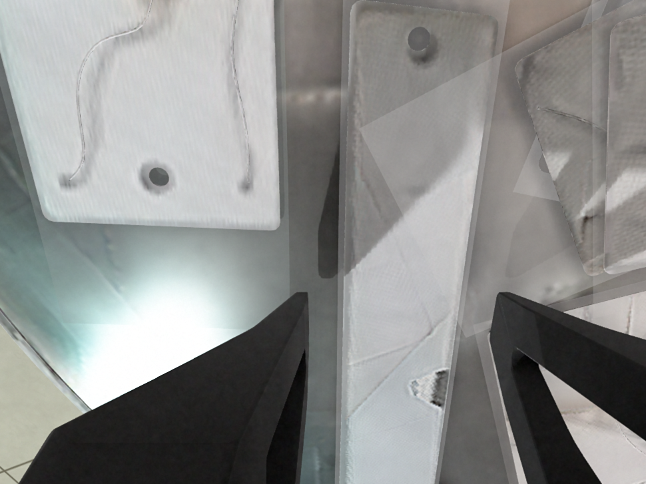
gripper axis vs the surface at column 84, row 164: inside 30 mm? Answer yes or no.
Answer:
No.
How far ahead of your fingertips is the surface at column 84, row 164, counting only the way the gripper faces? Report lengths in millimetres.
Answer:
Roughly 9 mm.
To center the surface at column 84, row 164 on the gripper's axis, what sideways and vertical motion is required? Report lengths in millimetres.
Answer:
In the end effector's frame, pointing the fingers straight at the surface at column 84, row 164 calls for a shift of 72 mm left and 35 mm up.
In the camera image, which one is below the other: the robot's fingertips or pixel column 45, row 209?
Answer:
The robot's fingertips appear below pixel column 45, row 209 in the camera image.
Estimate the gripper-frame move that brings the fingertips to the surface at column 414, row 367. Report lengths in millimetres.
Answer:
Move 6 mm right, 24 mm down and 9 mm forward.
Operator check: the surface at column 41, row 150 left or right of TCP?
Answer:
From what I can see, left.
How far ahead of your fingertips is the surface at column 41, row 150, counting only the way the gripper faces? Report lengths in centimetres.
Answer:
0.9 cm ahead.
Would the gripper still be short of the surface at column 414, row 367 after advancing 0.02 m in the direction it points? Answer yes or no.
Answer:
No.
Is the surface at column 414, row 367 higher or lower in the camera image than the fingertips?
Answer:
The surface at column 414, row 367 is lower in the camera image.
